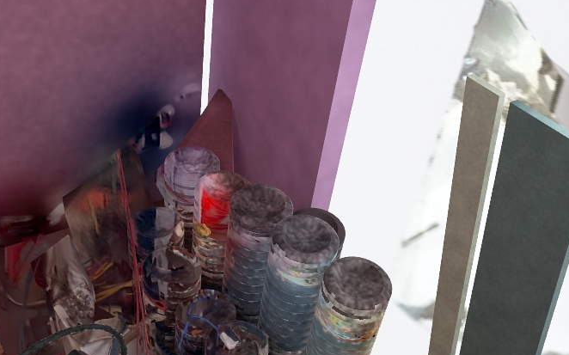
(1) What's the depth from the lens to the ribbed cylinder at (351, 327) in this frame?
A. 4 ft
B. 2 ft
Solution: A
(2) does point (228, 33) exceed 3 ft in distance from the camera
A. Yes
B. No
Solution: A
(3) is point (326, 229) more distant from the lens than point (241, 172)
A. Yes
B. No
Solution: B
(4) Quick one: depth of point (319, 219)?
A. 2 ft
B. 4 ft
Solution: B
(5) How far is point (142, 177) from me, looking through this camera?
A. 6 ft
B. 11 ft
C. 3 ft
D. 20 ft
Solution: A
